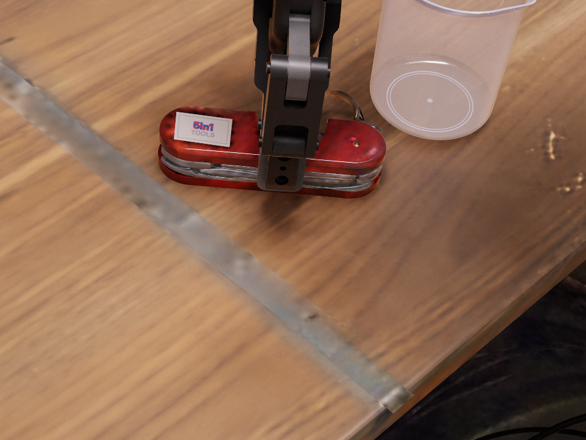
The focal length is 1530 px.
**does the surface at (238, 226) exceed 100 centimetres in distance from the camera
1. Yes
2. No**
2. No

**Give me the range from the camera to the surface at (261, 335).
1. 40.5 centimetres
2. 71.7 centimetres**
2. 71.7 centimetres

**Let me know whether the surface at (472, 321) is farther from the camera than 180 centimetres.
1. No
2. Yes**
1. No

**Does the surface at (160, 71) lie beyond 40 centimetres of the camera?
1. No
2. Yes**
2. Yes

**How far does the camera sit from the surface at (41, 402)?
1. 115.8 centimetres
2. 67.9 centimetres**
2. 67.9 centimetres

